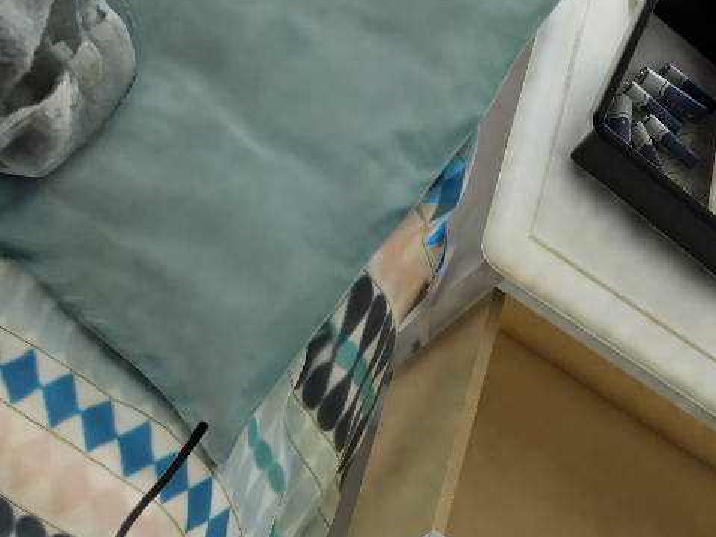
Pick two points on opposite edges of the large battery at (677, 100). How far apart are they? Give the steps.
Actual span: about 5.1 cm
Edge pixels: (636, 73), (702, 118)
Span in the image = sqrt((702 - 636)^2 + (118 - 73)^2) = 80 px
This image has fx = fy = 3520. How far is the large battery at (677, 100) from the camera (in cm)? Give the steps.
Distance from the camera = focal length * actual span / span in the image = 3520 * 5.1 / 80 = 224.4 cm
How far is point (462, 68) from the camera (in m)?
2.074
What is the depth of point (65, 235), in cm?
192.8
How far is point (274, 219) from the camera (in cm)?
197.1
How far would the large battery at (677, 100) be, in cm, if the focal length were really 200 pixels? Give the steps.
Distance from the camera = focal length * actual span / span in the image = 200 * 5.1 / 80 = 12.7 cm
